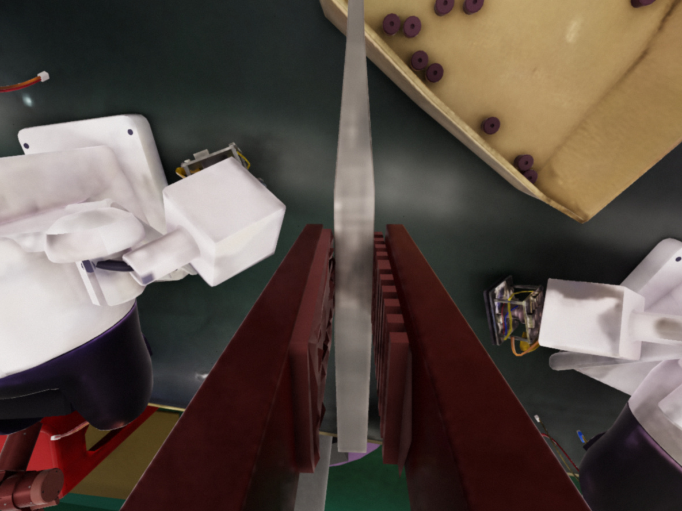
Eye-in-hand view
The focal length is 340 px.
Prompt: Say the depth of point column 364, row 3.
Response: Roughly 25.3 cm.

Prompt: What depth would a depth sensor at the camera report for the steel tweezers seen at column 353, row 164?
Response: Roughly 6.7 cm.

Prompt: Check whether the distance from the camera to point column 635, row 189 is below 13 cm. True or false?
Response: False.

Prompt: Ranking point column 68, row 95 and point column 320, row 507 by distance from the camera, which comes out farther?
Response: Point column 320, row 507.

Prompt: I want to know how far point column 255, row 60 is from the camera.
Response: Roughly 27.2 cm.

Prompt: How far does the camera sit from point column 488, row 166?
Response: Roughly 29.5 cm.

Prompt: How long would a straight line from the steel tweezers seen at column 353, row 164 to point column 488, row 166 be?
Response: Roughly 26.6 cm.

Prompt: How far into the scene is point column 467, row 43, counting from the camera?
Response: Roughly 26.0 cm.

